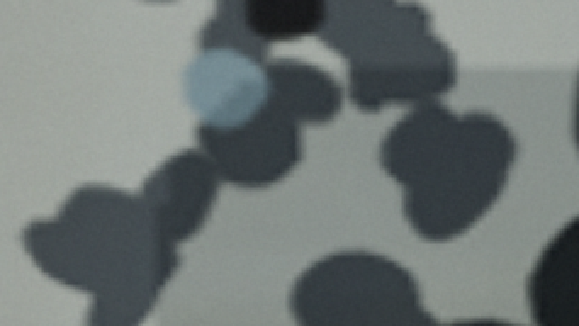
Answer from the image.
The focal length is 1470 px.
Operator: Taking 4 centimetres as the threshold, is the point at x=545, y=250 beyond it from the camera?
Robot: yes
Operator: What distance is the point at x=416, y=202 from the camera at? No need to be exact.
Robot: 6 centimetres
Operator: how far away is the point at x=481, y=253 from the camera in this shot
No need to be exact.
Robot: 6 centimetres
Operator: depth of the point at x=316, y=163
No need to be exact.
Robot: 6 centimetres
